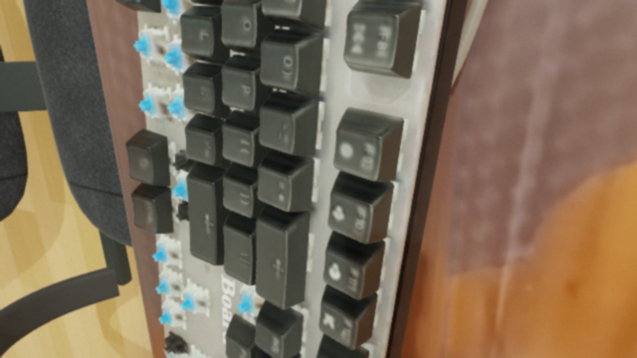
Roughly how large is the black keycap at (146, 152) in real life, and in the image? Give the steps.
True span: about 2.5 cm
Opposite edges: (145, 129), (149, 184)
Apparent span = sqrt((149 - 145)^2 + (184 - 129)^2) = 55 px
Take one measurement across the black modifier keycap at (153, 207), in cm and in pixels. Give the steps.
True span: about 1.8 cm
Opposite edges: (133, 209), (172, 206)
Apparent span = sqrt((172 - 133)^2 + (209 - 206)^2) = 39 px
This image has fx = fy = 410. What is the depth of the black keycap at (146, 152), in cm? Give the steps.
Distance = focal length * true span / apparent span = 410 * 2.5 / 55 = 18.6 cm
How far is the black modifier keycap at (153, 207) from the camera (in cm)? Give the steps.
Distance = focal length * true span / apparent span = 410 * 1.8 / 39 = 18.9 cm
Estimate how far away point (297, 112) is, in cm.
12.1
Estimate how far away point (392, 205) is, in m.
0.128
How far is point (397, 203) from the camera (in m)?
0.127
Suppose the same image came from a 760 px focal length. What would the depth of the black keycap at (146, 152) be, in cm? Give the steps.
Distance = focal length * true span / apparent span = 760 * 2.5 / 55 = 34.5 cm
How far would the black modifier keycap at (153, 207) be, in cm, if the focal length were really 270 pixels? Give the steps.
Distance = focal length * true span / apparent span = 270 * 1.8 / 39 = 12.5 cm
